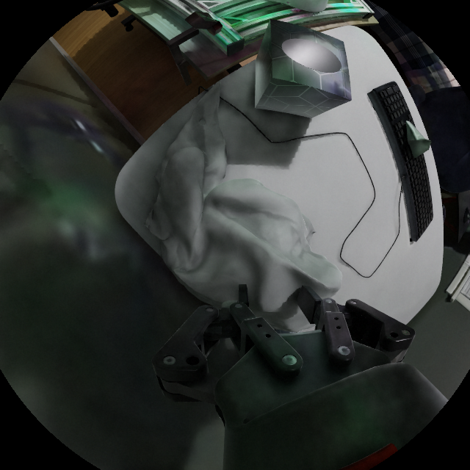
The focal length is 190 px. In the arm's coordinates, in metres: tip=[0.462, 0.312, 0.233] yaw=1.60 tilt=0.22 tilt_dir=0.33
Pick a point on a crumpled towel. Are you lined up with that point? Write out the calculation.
Crumpled towel: pixel (200, 209)
Spot straight below the gripper: (245, 225)
Offset right in the image ~ -0.073 m
Offset up in the image ~ 0.052 m
Image right, in the arm's axes = (cos(yaw), sin(yaw)) = (cos(1.60), sin(1.60)) = (-0.029, 1.000)
Image up, in the arm's axes = (-sin(yaw), cos(yaw)) = (-1.000, -0.029)
Move = offset right * image right + offset up * image up = -0.073 * (-0.029, 1.000) + 0.052 * (-1.000, -0.029) = (-0.050, -0.075) m
New position = tip + move = (0.462, 0.312) + (-0.050, -0.075) = (0.412, 0.237) m
Distance to move = sqrt((-0.050)**2 + (-0.075)**2) = 0.090 m
Lined up (within 0.02 m)? 0.090 >= 0.02, so no
